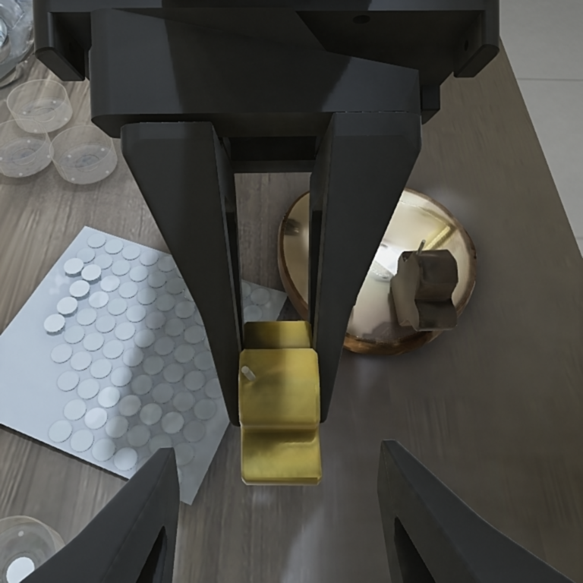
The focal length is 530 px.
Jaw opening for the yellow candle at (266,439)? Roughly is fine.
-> 2 centimetres
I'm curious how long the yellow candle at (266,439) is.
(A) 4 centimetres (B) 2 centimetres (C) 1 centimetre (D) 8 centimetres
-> (A)
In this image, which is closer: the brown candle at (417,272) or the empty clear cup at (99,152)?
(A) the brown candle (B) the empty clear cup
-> (A)
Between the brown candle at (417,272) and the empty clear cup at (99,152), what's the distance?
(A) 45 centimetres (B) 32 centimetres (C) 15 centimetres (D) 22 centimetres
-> (D)
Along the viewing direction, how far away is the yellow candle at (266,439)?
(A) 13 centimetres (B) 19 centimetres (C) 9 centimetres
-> (A)
